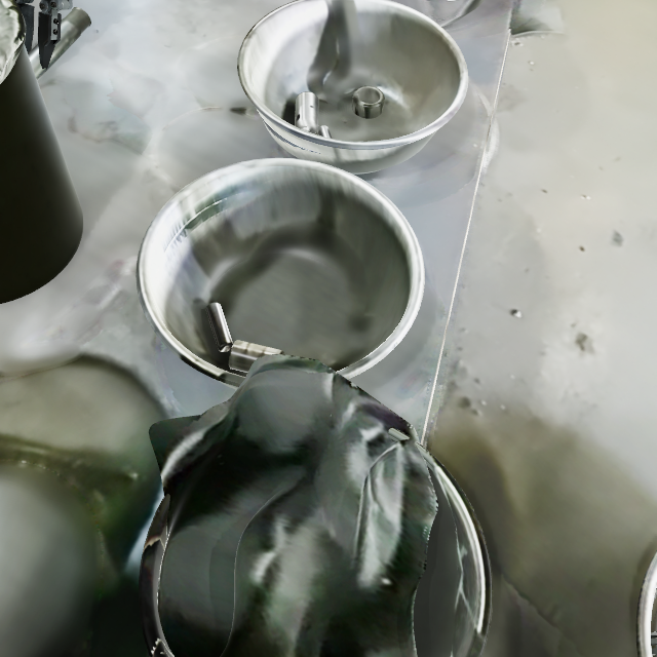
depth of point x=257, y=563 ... 0.40 metres
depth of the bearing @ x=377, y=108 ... 0.74 metres
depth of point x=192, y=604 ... 0.40 metres
